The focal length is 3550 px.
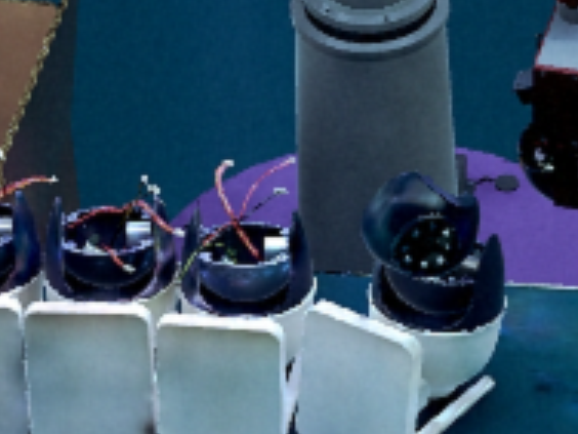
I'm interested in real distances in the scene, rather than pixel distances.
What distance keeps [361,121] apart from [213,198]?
454 mm

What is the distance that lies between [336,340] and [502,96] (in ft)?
5.452

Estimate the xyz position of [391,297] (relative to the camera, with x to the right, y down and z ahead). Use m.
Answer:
(0.090, 0.070, 3.102)

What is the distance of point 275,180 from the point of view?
13.233ft

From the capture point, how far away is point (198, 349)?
9.836 feet

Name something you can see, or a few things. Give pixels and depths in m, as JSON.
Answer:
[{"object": "white base housing", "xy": [259, 327], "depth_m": 2.982}]

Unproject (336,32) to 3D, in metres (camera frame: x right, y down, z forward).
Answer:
(0.048, -0.184, 3.545)

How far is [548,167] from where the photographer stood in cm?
295.5

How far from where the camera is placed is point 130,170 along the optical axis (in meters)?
4.543

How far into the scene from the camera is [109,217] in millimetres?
3167

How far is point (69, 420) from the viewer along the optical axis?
3061 mm

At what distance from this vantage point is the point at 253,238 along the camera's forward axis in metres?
3.145

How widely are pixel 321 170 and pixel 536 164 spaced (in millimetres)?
721

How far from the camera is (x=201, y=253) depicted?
3.088m
